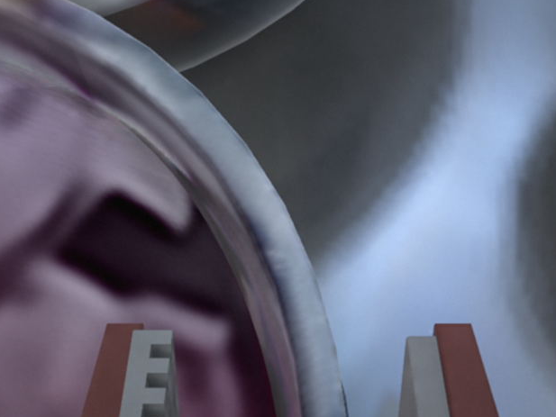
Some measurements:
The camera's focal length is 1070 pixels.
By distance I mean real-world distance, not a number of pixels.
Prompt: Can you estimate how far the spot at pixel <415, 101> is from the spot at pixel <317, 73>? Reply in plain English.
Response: The segment joining the spot at pixel <317, 73> and the spot at pixel <415, 101> has a length of 29 millimetres.

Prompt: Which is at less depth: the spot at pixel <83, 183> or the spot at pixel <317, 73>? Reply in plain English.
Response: Between the spot at pixel <83, 183> and the spot at pixel <317, 73>, the one closer to the camera is the spot at pixel <83, 183>.

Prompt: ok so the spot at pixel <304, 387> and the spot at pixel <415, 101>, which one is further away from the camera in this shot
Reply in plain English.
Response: Between the spot at pixel <304, 387> and the spot at pixel <415, 101>, the one lying at greater depth is the spot at pixel <415, 101>.

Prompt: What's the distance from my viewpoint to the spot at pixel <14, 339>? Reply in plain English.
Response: Measured from the camera, the spot at pixel <14, 339> is 142 millimetres away.

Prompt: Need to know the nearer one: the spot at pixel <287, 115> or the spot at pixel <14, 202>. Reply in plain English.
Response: Between the spot at pixel <14, 202> and the spot at pixel <287, 115>, the nearer to the camera turns out to be the spot at pixel <14, 202>.

